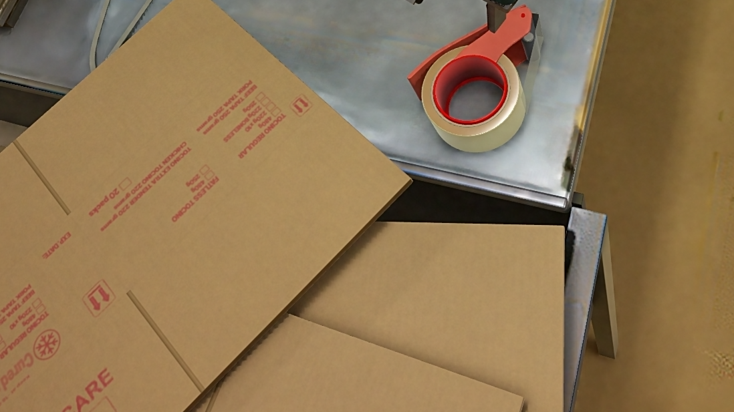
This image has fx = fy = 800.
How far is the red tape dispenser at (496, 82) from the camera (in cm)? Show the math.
Actual size: about 13.3 cm
Opposite edges: (429, 119), (540, 59)
Size in pixels = sqrt((540 - 429)^2 + (119 - 59)^2) = 126 px
Depth = focal length * actual size / size in pixels = 800 * 13.3 / 126 = 84.4 cm
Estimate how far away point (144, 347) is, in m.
0.706
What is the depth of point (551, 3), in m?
0.870
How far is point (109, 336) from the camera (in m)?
0.719
